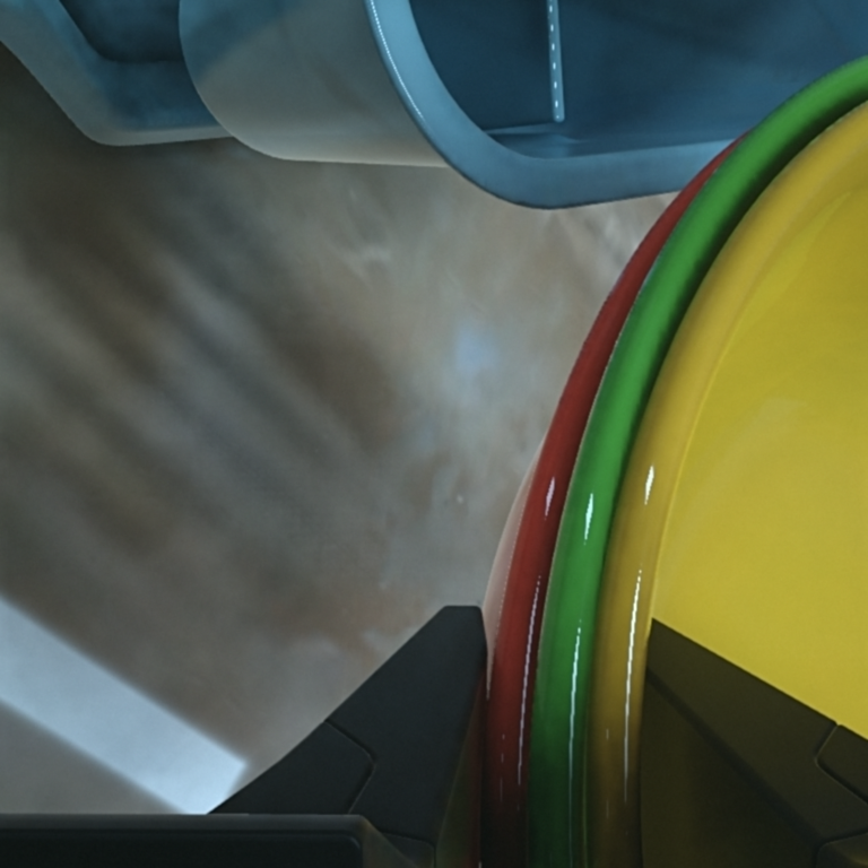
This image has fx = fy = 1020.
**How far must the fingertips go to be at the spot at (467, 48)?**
Something like 158 mm.

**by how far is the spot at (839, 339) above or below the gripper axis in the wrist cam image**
Moving 26 mm up aligns it.

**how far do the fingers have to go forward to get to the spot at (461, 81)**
142 mm ahead.

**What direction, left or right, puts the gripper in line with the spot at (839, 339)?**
It's right for the spot at (839, 339).

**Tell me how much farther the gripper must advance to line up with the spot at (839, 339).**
Something like 43 mm.

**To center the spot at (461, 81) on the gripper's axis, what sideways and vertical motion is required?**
Slide 4 mm left and 64 mm up.

